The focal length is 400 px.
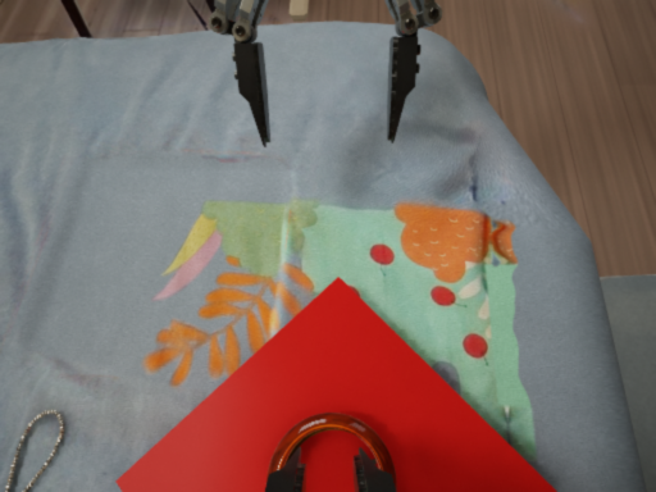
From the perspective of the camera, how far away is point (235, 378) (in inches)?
11.16

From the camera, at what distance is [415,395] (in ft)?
0.916

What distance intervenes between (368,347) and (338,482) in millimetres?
88

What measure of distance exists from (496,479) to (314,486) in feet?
0.388

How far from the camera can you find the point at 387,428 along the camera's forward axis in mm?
271

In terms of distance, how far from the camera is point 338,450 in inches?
10.46

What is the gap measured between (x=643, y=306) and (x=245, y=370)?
0.602 metres

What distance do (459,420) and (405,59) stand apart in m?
0.235

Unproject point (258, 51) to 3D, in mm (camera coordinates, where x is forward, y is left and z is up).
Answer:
(226, 40, 110)

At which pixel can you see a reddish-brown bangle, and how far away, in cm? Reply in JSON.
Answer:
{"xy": [310, 427], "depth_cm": 24.2}

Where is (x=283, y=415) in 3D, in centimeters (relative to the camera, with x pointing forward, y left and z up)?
(27.4, 3.0, -11.7)

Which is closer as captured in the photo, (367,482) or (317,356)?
(367,482)

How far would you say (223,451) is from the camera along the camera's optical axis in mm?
266

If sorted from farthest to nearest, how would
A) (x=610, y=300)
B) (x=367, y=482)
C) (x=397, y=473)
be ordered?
1. (x=610, y=300)
2. (x=397, y=473)
3. (x=367, y=482)

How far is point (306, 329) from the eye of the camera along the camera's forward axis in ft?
0.974

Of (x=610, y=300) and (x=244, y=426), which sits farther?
(x=610, y=300)

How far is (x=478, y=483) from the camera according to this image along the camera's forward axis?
0.847ft

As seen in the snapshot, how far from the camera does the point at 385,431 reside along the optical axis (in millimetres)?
270
